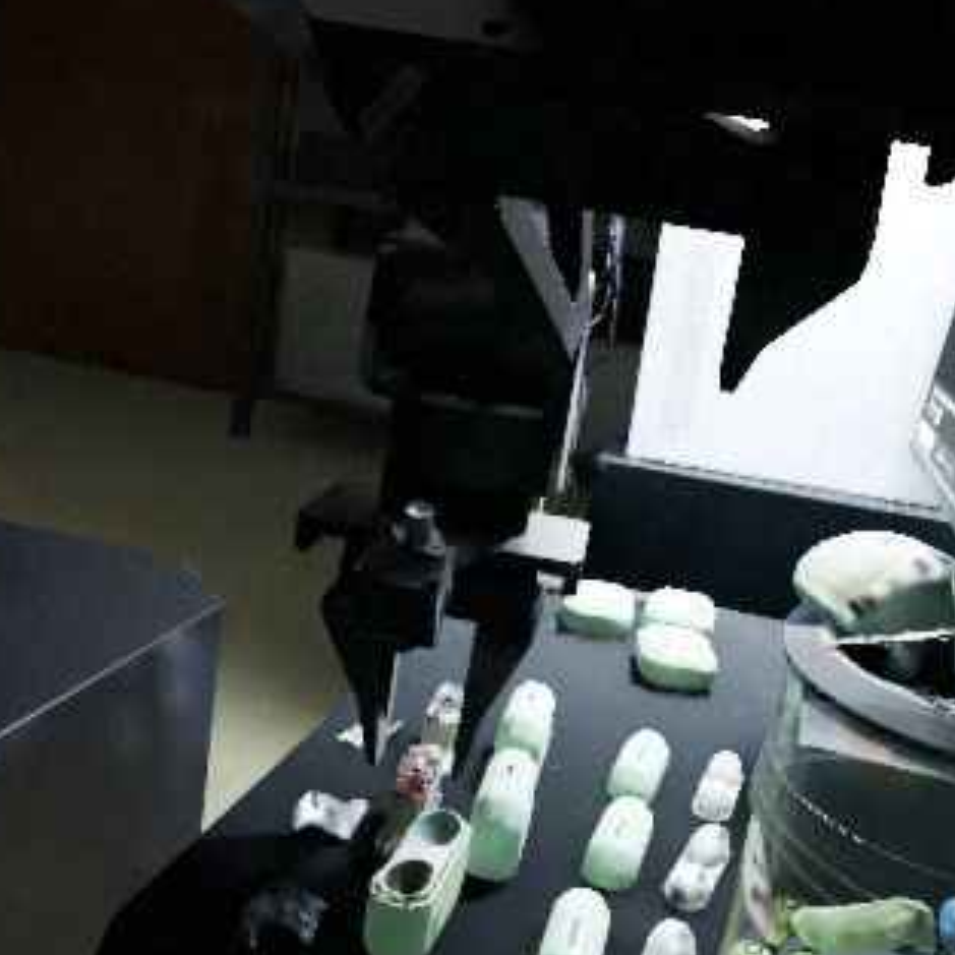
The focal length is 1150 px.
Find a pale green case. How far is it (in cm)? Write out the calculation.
Position in the image: (660, 648)
Opposite edges: (638, 657), (713, 657)
Size in the image = 713 - 638 = 75 px
Real size ~ 4.2 cm
Depth = focal length * real size / size in the image = 1150 * 4.2 / 75 = 64.4 cm
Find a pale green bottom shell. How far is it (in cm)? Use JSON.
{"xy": [389, 944], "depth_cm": 35.5}
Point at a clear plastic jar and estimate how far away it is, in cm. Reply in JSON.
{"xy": [932, 883], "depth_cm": 31.0}
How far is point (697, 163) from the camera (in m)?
0.18
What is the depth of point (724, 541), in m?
0.83
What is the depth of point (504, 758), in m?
0.46
